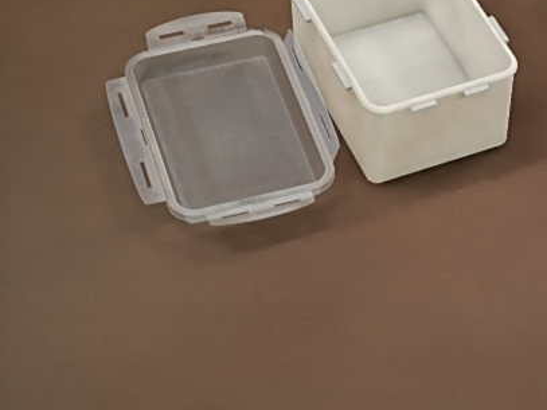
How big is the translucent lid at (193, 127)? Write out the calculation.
Actual size: about 19.0 cm
Edges: (123, 151), (318, 86)
Apparent size = sqrt((318 - 123)^2 + (151 - 86)^2) = 206 px
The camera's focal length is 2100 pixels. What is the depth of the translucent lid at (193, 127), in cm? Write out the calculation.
Distance = focal length * actual size / apparent size = 2100 * 19.0 / 206 = 193.7 cm
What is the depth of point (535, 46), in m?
2.070
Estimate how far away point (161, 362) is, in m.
1.783
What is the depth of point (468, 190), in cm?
193.1
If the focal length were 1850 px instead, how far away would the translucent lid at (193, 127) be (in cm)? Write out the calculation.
Distance = focal length * actual size / apparent size = 1850 * 19.0 / 206 = 170.6 cm
